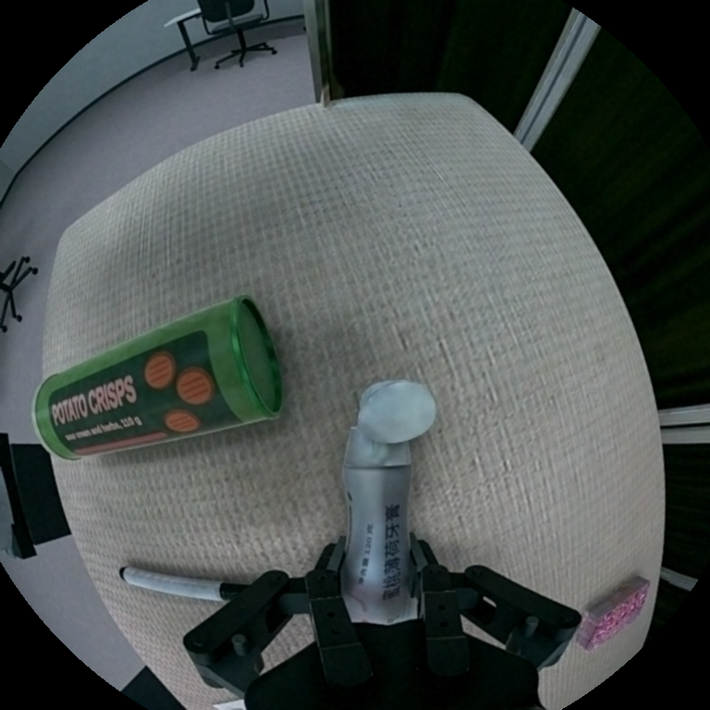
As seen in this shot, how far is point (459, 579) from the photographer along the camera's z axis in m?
0.092

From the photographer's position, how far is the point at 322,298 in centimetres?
18.6

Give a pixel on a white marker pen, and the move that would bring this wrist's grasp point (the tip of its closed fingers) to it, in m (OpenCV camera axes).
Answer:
(190, 586), offset (-0.128, 0.054, -0.002)

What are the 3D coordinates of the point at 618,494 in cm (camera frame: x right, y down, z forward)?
(23.7, 12.5, 15.2)

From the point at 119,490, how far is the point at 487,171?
0.437m

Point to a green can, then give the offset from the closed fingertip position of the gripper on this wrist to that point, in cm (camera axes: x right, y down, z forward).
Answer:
(96,397), offset (-14.9, -8.8, -2.6)

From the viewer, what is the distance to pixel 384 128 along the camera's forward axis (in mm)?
227

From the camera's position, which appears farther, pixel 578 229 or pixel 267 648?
pixel 578 229

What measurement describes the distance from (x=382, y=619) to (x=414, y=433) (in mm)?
108

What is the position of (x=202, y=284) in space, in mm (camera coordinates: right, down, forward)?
(-115, -54, 189)

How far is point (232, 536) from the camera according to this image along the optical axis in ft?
0.499

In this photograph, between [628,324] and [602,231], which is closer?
[628,324]

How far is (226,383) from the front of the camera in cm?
11.1

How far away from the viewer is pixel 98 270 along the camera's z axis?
196mm

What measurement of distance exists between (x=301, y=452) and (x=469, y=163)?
0.292m

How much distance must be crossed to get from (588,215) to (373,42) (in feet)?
1.389

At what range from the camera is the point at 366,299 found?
185 mm

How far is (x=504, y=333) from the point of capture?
0.181 m

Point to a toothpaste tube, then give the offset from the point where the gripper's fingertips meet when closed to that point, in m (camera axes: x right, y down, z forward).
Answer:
(373,504), offset (-0.004, -0.045, -0.020)

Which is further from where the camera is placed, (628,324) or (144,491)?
(628,324)
